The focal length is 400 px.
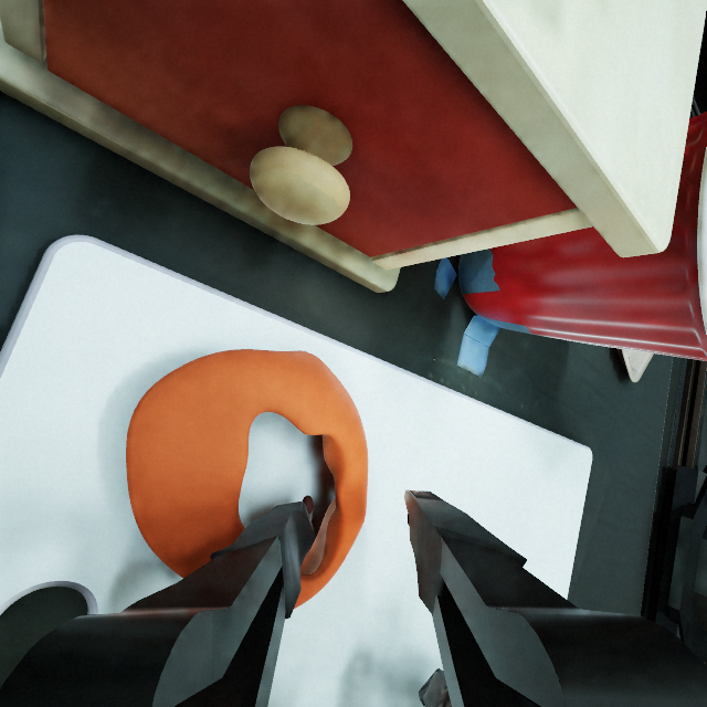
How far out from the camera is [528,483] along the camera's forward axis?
0.261 meters

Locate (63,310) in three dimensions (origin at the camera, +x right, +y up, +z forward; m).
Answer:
(-0.081, 0.012, 0.111)

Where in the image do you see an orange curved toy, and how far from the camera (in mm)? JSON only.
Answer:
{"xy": [183, 412], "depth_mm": 113}

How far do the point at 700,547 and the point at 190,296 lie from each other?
21.02 inches

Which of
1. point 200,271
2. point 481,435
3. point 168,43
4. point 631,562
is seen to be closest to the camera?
point 168,43

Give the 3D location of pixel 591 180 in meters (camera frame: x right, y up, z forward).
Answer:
(0.047, 0.034, 0.079)

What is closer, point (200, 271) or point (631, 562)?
point (200, 271)

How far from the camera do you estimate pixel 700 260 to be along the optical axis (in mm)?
120

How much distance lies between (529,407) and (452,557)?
0.209 metres

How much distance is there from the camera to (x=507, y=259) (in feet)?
0.600

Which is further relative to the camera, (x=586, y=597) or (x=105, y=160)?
(x=586, y=597)

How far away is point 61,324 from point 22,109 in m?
0.059

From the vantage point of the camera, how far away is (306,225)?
5.95 inches

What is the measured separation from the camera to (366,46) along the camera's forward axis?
0.237 feet

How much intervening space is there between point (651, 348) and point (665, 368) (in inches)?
13.59

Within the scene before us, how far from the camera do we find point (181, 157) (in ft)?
0.407

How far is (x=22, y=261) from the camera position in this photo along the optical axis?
0.110 metres

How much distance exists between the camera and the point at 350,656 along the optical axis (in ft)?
0.582
